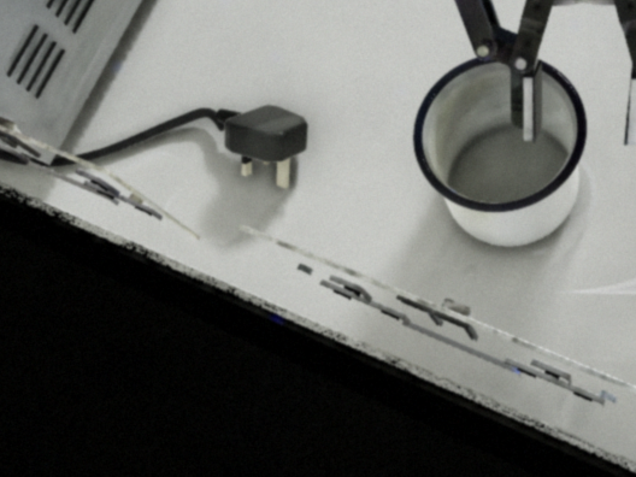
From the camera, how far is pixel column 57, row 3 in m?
0.577 metres

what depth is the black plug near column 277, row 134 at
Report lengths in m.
0.555 metres

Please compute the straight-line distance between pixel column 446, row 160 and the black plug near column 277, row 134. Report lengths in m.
0.106 metres

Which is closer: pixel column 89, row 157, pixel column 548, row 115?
Pixel column 548, row 115

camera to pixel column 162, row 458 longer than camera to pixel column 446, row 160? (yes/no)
Yes

